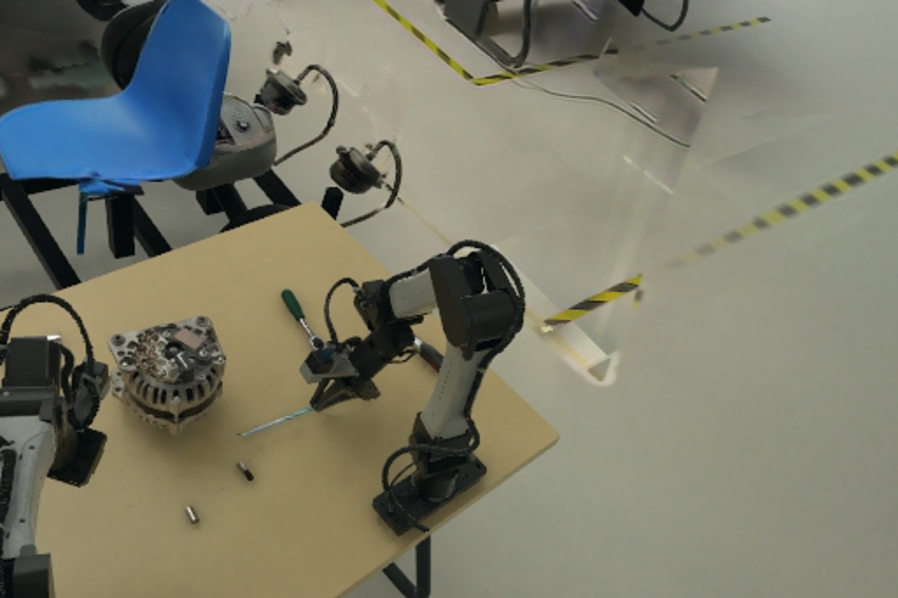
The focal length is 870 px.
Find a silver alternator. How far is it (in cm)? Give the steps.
Position in the image: (153, 382)
Endpoints: (112, 391), (225, 367)
Size in pixels = √((225 − 112)² + (391 − 367)²) = 116 px
Physical size ≈ 18.3 cm
Depth = focal length × physical size / size in pixels = 870 × 18.3 / 116 = 137.2 cm
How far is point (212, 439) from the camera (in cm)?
137.7
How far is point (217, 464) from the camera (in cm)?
134.9
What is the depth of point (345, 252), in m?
1.757
